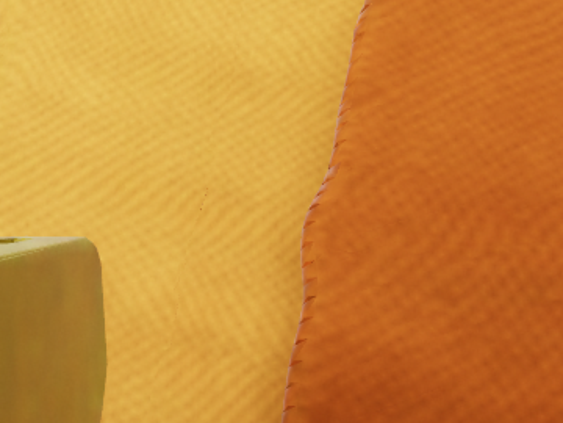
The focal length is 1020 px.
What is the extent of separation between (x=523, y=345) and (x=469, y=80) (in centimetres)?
3.5

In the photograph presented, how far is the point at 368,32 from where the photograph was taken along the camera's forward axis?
131 mm

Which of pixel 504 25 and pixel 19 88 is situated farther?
pixel 19 88

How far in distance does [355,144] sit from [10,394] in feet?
0.243

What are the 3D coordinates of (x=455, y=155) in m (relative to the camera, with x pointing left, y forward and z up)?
(-0.022, 0.127, 0.007)

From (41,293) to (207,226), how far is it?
0.084 meters

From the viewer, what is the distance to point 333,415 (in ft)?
0.363

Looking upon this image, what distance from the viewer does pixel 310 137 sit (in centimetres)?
15.7

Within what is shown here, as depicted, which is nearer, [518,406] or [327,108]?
[518,406]

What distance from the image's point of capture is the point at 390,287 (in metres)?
0.116

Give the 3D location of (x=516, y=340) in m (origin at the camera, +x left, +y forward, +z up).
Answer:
(-0.026, 0.113, -0.014)

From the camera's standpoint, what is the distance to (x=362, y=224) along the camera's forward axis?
12.2 cm

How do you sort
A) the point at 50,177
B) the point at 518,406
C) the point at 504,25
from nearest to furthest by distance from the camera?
the point at 518,406
the point at 504,25
the point at 50,177

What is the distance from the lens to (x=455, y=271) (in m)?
0.118

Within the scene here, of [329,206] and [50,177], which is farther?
[50,177]

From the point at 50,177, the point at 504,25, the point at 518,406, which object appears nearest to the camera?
the point at 518,406

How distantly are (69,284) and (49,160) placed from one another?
8.8 centimetres

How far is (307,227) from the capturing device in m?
0.123

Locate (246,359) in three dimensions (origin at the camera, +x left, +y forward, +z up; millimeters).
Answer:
(5, 145, -21)

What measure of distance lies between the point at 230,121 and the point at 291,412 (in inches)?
2.34

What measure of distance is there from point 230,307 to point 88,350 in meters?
0.067

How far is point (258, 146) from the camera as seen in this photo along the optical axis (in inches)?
6.19

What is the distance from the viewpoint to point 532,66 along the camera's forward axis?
0.129 metres
